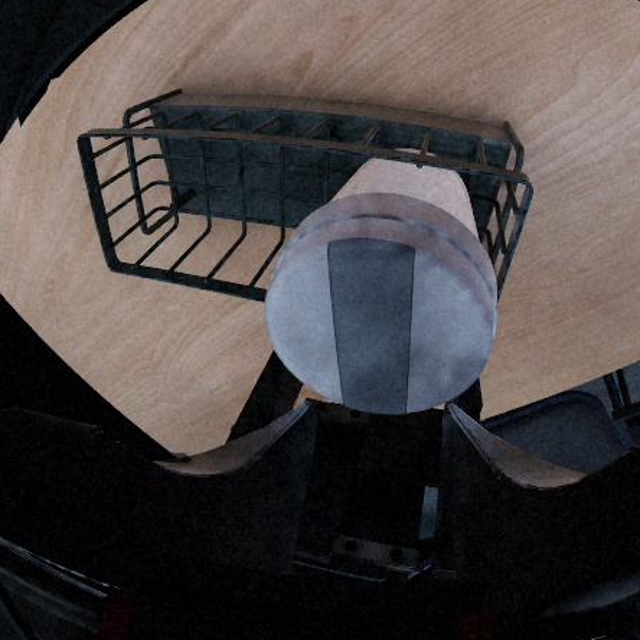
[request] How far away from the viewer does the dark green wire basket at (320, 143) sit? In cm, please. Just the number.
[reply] 17
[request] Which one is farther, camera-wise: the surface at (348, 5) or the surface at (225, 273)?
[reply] surface at (225, 273)
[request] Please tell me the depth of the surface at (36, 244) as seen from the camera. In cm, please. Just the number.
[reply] 42
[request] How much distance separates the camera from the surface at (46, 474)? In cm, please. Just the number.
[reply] 4
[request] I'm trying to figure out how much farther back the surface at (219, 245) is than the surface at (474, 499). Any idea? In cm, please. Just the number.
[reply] 25
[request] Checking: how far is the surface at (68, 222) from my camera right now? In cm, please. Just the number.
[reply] 38
